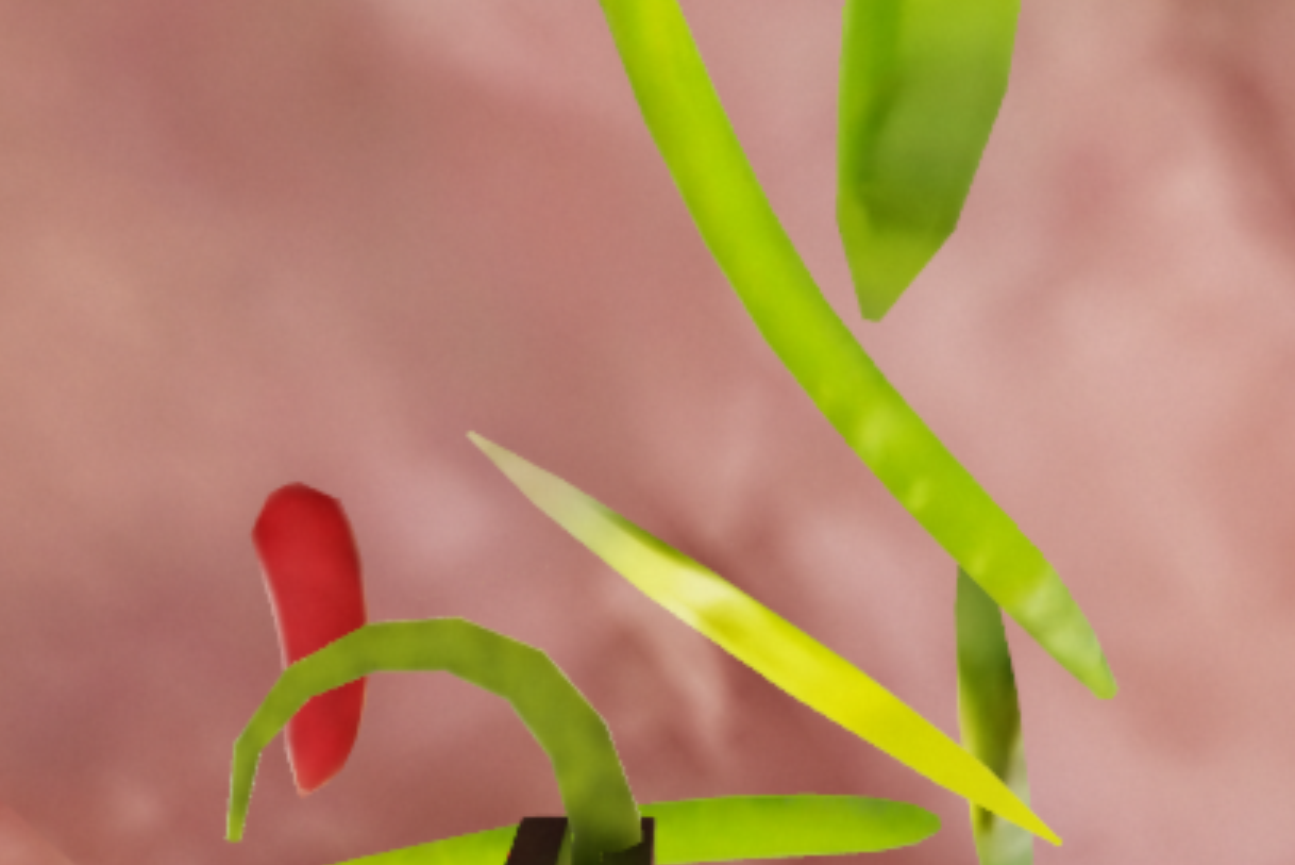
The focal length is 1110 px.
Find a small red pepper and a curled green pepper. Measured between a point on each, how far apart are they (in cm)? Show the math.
Small red pepper: pixel (323, 563), depth ≈ 20.1 cm
Curled green pepper: pixel (591, 758), depth ≈ 14.6 cm
Offset in the image plane ≈ 5.5 cm
Depth offset = 20.1 − 14.6 = 5.5 cm
Total distance = √(offset in the image plane² + depth offset²) = √(5.5² + 5.5²) = 7.8 cm
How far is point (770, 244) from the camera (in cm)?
18.6
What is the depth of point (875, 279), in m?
0.182
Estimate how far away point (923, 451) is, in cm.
19.0
